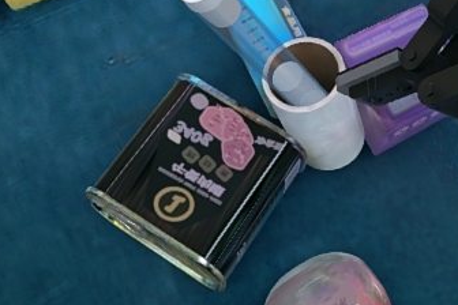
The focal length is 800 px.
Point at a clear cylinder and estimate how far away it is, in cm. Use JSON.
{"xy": [252, 38], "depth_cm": 39.1}
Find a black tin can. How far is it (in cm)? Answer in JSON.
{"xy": [206, 154], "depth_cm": 46.9}
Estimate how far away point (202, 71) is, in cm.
55.0
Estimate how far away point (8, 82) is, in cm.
53.5
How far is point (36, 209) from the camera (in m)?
0.50
